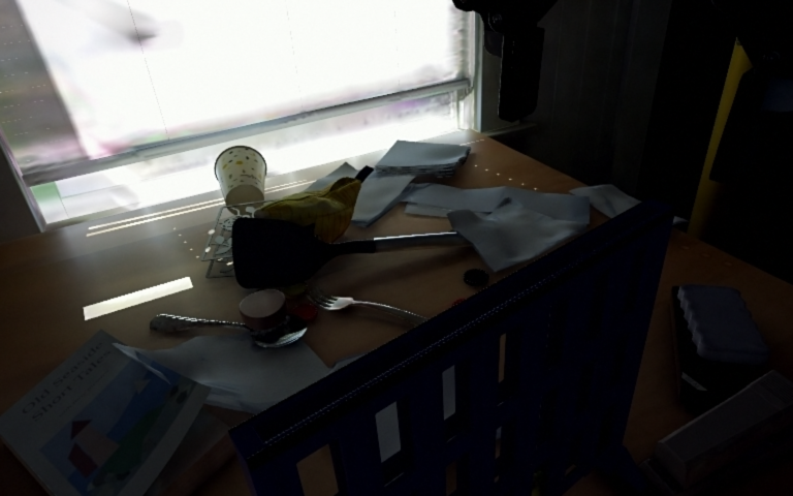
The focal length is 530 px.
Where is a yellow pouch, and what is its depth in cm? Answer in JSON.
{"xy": [303, 208], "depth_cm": 67.9}
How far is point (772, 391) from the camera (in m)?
0.419
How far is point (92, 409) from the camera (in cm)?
47.6
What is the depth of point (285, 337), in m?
0.599
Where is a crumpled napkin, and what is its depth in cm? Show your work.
Pixel: (529, 235)
Edges: (467, 242), (586, 228)
Size in pixels = √((586 - 467)² + (242 - 228)²) = 120 px
Real size ≈ 17.2 cm
Depth = focal length × real size / size in pixels = 530 × 17.2 / 120 = 76.0 cm
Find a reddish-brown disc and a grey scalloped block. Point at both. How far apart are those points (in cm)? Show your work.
Reddish-brown disc: pixel (272, 302), depth ≈ 60.7 cm
Grey scalloped block: pixel (717, 312), depth ≈ 52.0 cm
Gap in the image plane ≈ 45.6 cm
Depth gap = 60.7 - 52.0 = 8.7 cm
Straight-line distance = √(gap in the image plane² + depth gap²) = √(45.6² + 8.7²) = 46.4 cm
